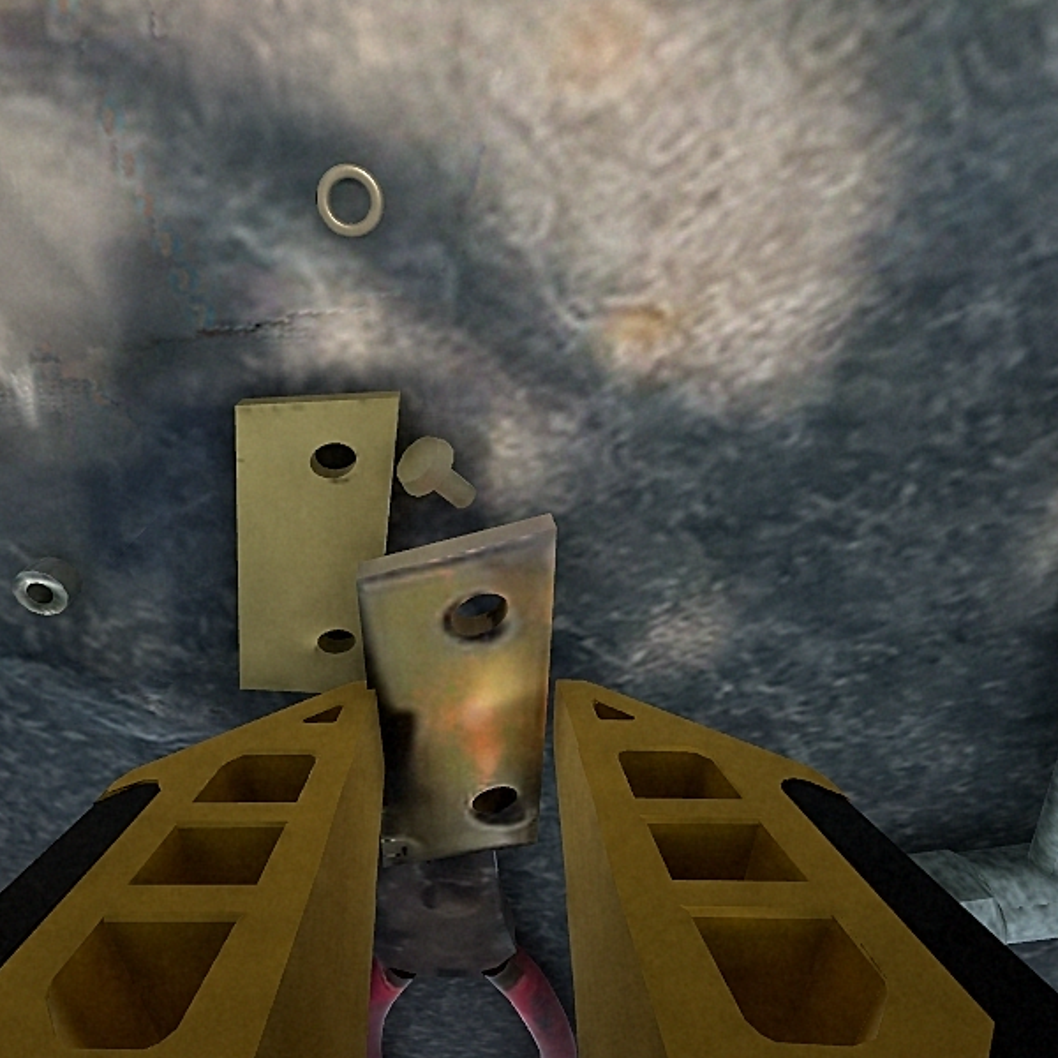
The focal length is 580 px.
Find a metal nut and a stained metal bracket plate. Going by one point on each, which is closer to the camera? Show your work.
Metal nut: at (52, 593), depth ~ 11.6 cm
Stained metal bracket plate: at (468, 715), depth ~ 8.8 cm
Comparison: 8.8 < 11.6
Closer to the camera: stained metal bracket plate
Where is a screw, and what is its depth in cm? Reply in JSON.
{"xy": [432, 473], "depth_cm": 9.3}
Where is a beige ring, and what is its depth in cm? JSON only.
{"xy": [348, 231], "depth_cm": 8.6}
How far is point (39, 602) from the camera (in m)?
0.11
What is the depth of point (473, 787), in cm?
9.5
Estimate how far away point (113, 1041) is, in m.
0.05
